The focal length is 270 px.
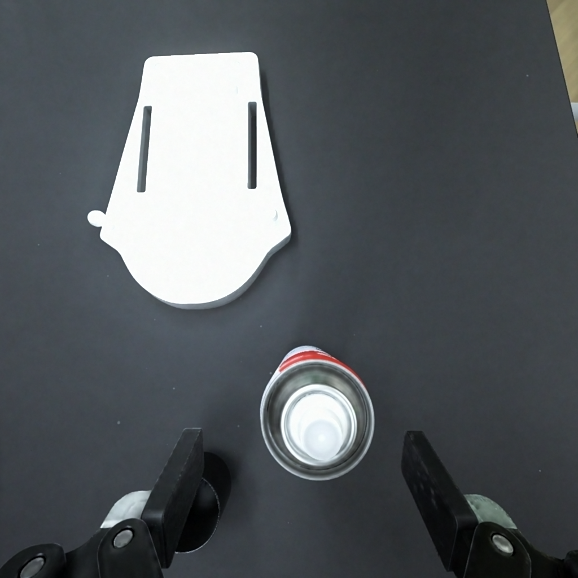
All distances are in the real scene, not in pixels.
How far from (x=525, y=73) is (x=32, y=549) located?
51.0 centimetres

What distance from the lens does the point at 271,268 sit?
28.0cm

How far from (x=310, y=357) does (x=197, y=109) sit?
294 mm

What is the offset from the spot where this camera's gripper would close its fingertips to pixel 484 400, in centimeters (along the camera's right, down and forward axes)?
(17.3, 3.8, 12.1)

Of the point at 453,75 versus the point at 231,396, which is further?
the point at 453,75

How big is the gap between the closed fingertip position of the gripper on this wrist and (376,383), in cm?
15.0

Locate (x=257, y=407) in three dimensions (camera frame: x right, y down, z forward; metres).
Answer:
(-0.030, 0.111, 0.258)

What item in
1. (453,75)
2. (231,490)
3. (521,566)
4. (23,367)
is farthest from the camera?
(453,75)

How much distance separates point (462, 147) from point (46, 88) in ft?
1.58

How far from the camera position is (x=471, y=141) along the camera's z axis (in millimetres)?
296

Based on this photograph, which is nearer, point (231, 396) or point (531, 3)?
point (231, 396)

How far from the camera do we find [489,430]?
0.25m

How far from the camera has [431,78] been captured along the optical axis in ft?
1.02

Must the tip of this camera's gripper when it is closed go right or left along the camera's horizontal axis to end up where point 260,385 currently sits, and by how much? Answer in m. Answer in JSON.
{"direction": "left", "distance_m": 0.033}

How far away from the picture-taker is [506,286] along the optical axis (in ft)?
0.88

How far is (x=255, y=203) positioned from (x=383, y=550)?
33.0cm

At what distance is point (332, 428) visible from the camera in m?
0.10

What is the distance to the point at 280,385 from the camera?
12.6cm

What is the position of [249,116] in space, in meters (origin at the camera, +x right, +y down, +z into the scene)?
(-0.043, -0.188, 0.299)

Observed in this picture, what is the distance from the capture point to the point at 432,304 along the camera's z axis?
0.881 feet

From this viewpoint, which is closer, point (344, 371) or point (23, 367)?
point (344, 371)

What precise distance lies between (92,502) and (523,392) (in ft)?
1.33

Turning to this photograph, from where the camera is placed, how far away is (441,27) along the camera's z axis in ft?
1.05

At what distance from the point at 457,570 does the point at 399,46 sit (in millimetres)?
442

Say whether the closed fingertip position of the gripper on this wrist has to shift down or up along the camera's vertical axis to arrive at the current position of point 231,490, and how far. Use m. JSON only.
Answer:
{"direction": "down", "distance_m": 0.117}

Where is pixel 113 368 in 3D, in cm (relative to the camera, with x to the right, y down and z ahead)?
(-17.1, 7.8, 26.9)

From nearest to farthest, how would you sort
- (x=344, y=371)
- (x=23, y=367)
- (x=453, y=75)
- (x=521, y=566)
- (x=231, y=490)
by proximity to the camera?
(x=521, y=566), (x=344, y=371), (x=231, y=490), (x=23, y=367), (x=453, y=75)
